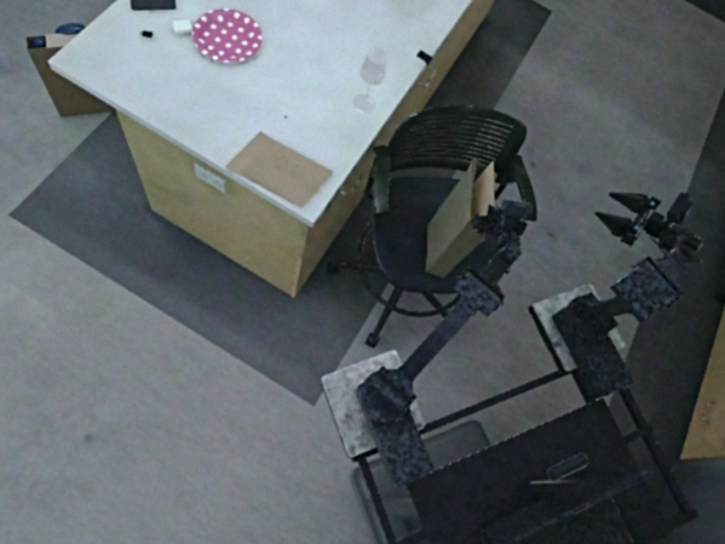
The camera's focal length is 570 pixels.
(1) Compute the depth of the brown open-topped container @ x=447, y=247 in camera coordinates. Reply in plain English.
Solution: It's roughly 1.87 m from the lens.
(2) Please compute the straight-line distance between the black seat @ x=410, y=205 and the brown open-topped container @ x=447, y=247. Reply in plain English.
Solution: 0.35 m
(3) What distance separates the pink plate @ x=229, y=39 from the camera? Reply in plain English.
Solution: Roughly 1.88 m from the viewpoint.
(4) Camera distance of the wine glass @ x=377, y=74? Reply in plain English.
Solution: Looks like 1.70 m.
(5) Between the wine glass @ x=377, y=74 and the point at x=113, y=326, how far is it? Reply in plain English.
Solution: Close to 1.52 m.
(6) Out of the black seat @ x=410, y=205 and the flat tan sheet @ x=303, y=173, which is closer in? Reply in plain English.
Solution: The flat tan sheet is nearer the lens.
